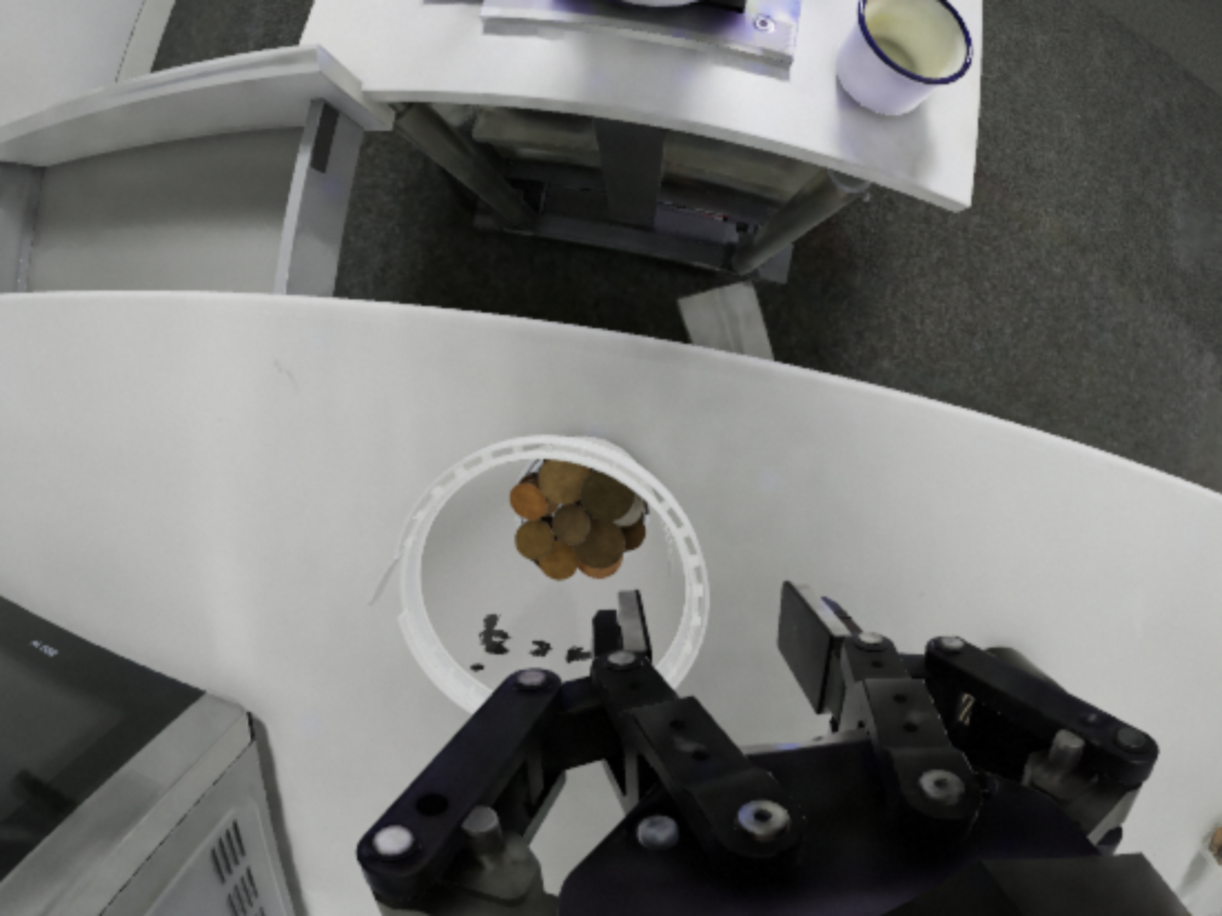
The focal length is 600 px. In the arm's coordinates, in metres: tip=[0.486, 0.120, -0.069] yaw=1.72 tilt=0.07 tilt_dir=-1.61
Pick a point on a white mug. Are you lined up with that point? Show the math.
White mug: pixel (874, 67)
Where the gripper would land: (705, 595)
Error right in the picture: about 0.159 m
Error up in the picture: about 0.293 m
Picture right, in the arm's axes = (cos(yaw), sin(yaw)) = (cos(1.72), sin(1.72)) = (-0.149, 0.989)
Picture up, in the arm's axes = (-sin(yaw), cos(yaw)) = (-0.989, -0.149)
Move = error right * picture right + error up * picture up = 0.159 * (-0.149, 0.989) + 0.293 * (-0.989, -0.149) = (-0.313, 0.114) m
New position = tip + move = (0.486, 0.120) + (-0.313, 0.114) = (0.173, 0.234) m
Length of the move = sqrt((-0.313)^2 + 0.114^2) = 0.333 m
Lined up (within 0.02 m)? 0.333 >= 0.02, so no
